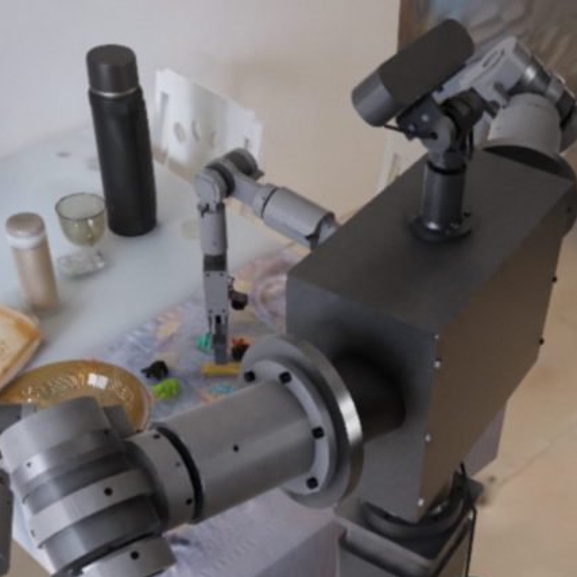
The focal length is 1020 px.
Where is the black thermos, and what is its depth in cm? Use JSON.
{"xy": [132, 201], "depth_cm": 217.9}
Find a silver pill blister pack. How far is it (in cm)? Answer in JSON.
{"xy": [86, 262], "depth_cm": 213.9}
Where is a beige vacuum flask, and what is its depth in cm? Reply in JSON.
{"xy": [34, 275], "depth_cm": 195.2}
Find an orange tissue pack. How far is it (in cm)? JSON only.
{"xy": [7, 340], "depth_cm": 189.9}
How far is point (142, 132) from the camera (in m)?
2.101
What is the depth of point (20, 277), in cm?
195.9
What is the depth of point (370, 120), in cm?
90.5
